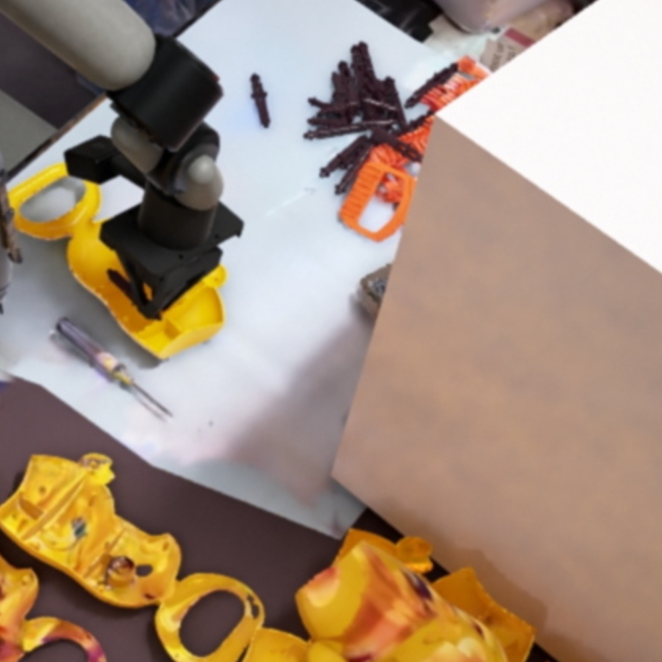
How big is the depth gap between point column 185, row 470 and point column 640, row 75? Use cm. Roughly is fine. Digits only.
36

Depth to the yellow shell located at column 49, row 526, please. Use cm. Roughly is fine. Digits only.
111

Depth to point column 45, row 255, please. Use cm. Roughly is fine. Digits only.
124

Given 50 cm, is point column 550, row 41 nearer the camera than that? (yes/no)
No.

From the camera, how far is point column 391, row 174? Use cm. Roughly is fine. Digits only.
130

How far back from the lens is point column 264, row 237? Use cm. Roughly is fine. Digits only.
128

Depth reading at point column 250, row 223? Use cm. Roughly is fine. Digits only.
128

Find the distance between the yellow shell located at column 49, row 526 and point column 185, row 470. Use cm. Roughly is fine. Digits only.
12

